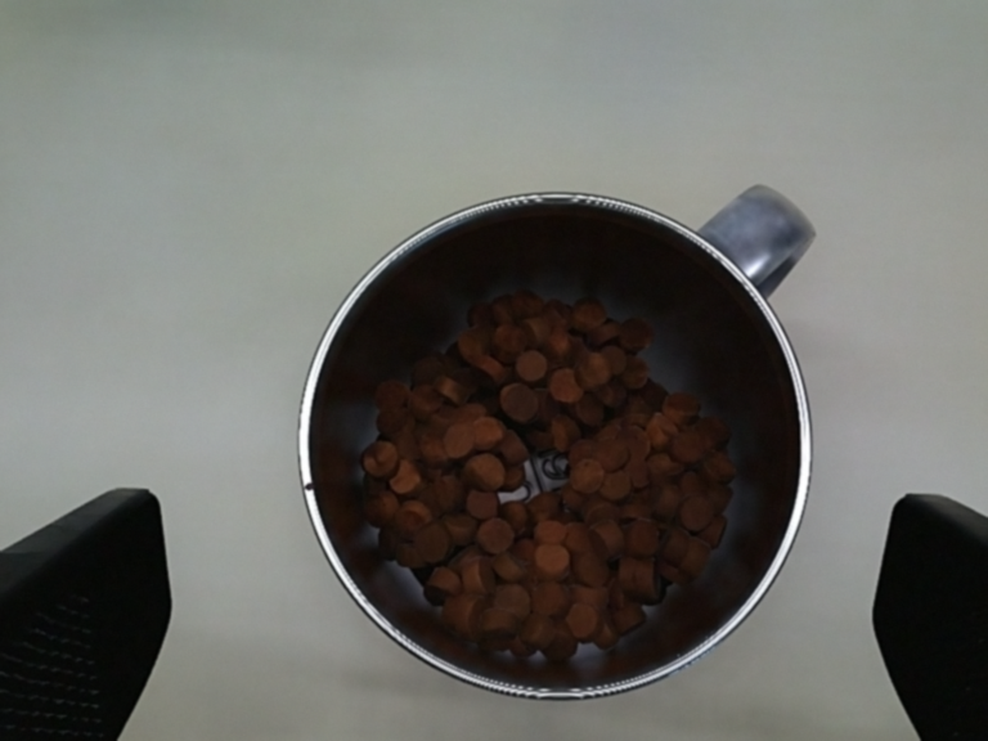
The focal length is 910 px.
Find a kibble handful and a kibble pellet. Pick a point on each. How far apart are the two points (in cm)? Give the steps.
Kibble handful: at (443, 435), depth ≈ 18.2 cm
Kibble pellet: at (521, 403), depth ≈ 18.1 cm
Offset across the image ≈ 1.7 cm
Depth offset = 18.2 - 18.1 = 0.1 cm
Straight-line distance = sqrt(offset across the image^2 + depth offset^2) = sqrt(1.7^2 + 0.1^2) = 1.7 cm
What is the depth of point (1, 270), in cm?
24.0
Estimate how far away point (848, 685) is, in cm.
21.1
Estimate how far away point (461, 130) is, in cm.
24.7
